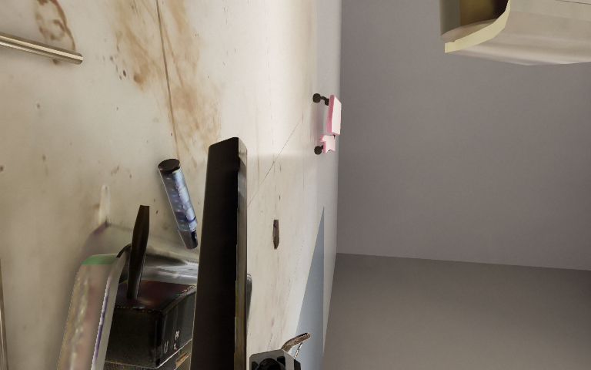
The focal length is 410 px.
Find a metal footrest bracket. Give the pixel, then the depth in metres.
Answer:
(292, 342), 1.044 metres

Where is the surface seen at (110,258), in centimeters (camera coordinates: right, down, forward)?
(-16.4, 6.5, 36.2)

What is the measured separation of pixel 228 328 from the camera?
266mm

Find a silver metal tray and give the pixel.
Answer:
(92, 322)

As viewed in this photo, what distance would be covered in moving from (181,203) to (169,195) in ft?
0.061

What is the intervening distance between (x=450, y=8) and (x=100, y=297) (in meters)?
0.346

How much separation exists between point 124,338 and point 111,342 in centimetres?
1.3

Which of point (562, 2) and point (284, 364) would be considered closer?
point (562, 2)

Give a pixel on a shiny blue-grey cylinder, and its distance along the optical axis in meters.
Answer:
(178, 190), 0.518 meters

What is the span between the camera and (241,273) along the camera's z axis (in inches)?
11.69

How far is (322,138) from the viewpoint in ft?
6.262

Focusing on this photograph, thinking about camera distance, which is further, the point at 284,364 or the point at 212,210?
the point at 284,364

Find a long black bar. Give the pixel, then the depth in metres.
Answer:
[226,259], 0.297 metres

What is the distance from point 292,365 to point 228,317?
109 mm

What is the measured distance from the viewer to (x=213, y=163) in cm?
36.2

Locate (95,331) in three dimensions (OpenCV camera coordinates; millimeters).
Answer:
(-165, 121, 338)

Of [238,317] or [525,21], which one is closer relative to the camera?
[525,21]

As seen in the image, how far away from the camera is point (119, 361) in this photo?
36.1 cm

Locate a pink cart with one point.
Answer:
[330,125]

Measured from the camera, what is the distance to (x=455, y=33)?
10.6 centimetres

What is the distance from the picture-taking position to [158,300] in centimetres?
38.4

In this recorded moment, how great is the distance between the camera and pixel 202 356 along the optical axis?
261 mm
